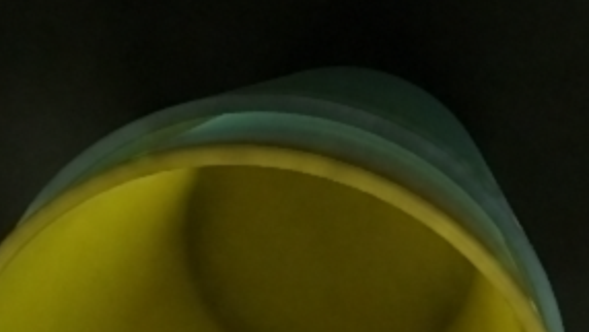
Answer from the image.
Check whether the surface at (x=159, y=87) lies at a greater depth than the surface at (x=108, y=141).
yep
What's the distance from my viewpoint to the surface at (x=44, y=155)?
about 0.275 metres
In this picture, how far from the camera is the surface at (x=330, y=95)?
about 0.185 metres
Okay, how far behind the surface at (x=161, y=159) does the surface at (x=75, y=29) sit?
about 0.108 metres
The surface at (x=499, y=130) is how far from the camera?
about 0.261 metres
